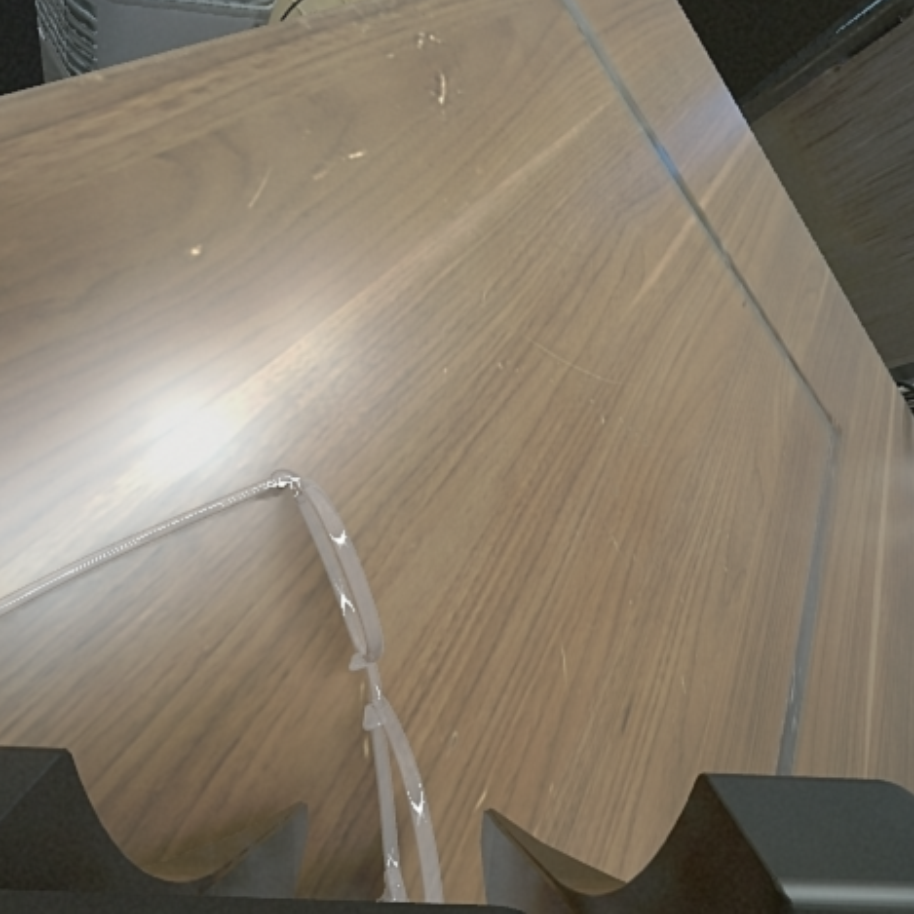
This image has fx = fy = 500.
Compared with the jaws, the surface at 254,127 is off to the left.
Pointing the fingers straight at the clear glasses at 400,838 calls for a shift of 0 inches right and 1 inch down.
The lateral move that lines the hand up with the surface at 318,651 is 1 inch left.
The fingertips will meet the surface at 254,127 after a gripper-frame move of 2 inches left, 8 inches up and 5 inches forward.
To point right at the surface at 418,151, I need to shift 0 inches right and 8 inches up.
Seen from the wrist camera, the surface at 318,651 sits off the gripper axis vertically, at 1 inch up.
